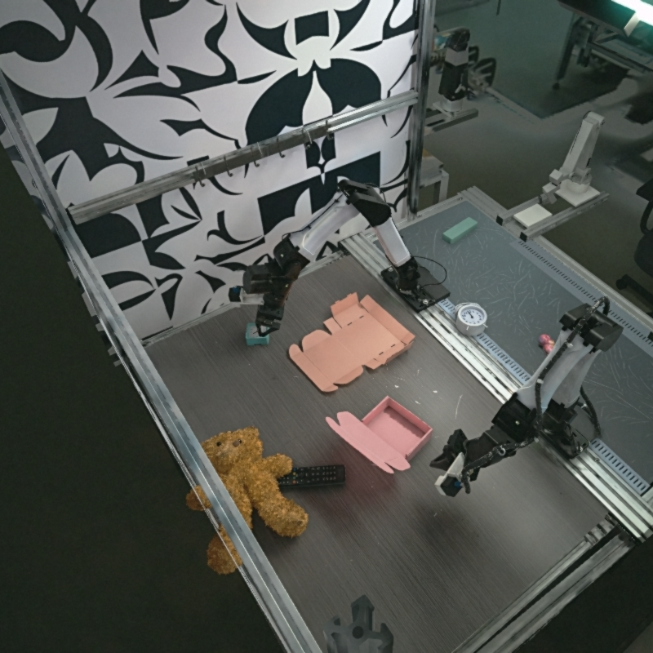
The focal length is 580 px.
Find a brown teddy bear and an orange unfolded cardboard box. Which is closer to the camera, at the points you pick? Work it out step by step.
Brown teddy bear: pixel (236, 471), depth ≈ 131.3 cm
Orange unfolded cardboard box: pixel (374, 339), depth ≈ 168.0 cm
Compare the depths: 131.3 < 168.0
Answer: brown teddy bear
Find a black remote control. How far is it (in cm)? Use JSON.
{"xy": [295, 478], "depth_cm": 135.9}
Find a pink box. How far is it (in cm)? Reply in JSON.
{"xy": [397, 441], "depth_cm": 146.4}
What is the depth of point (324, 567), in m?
1.250
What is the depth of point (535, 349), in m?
1.687
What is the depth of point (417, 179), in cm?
194.3
